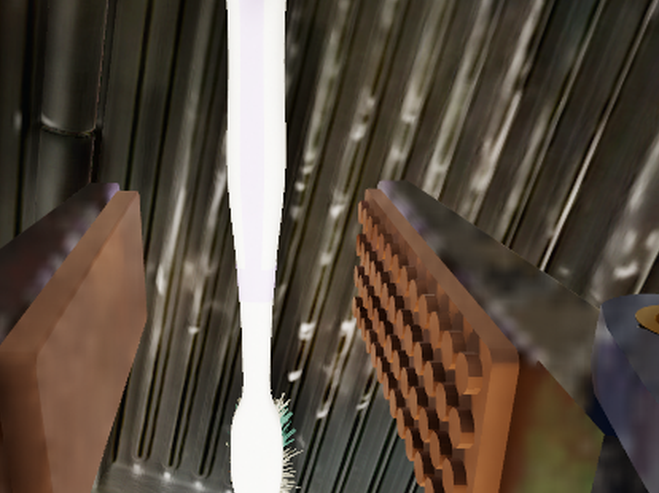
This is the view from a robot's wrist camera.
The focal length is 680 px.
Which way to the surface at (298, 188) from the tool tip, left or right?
Right
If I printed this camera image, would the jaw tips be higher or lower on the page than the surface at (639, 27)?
Lower
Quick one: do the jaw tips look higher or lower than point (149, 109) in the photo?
Lower
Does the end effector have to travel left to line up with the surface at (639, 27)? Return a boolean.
False
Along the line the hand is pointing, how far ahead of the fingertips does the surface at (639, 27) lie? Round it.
4 centimetres
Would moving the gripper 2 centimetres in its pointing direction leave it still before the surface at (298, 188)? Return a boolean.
True
